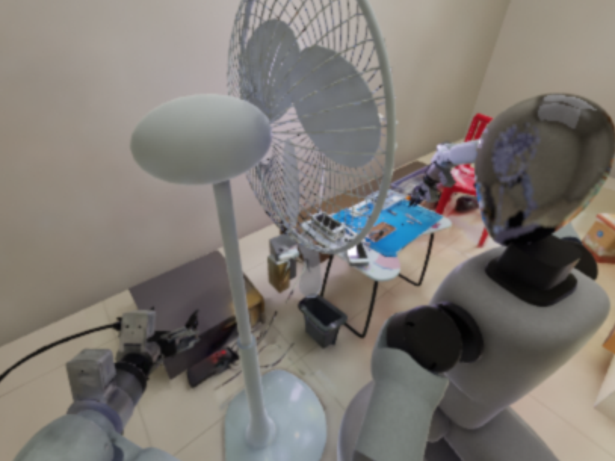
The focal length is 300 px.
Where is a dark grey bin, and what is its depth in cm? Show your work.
Position in the image: (325, 318)
Opposite edges: (301, 299), (336, 334)
Span in pixels = sqrt((336 - 301)**2 + (334 - 299)**2) = 49 px
Real span ~ 21.1 cm
Distance from the camera = focal length * real span / span in pixels = 300 * 21.1 / 49 = 129.2 cm
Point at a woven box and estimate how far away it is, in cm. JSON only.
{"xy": [596, 241], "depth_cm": 179.9}
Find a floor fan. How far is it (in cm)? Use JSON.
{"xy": [287, 405], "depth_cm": 107.9}
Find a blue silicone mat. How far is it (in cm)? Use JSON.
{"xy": [402, 233], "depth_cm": 130.8}
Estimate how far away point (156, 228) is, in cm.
155.8
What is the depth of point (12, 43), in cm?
95.1
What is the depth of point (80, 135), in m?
1.17
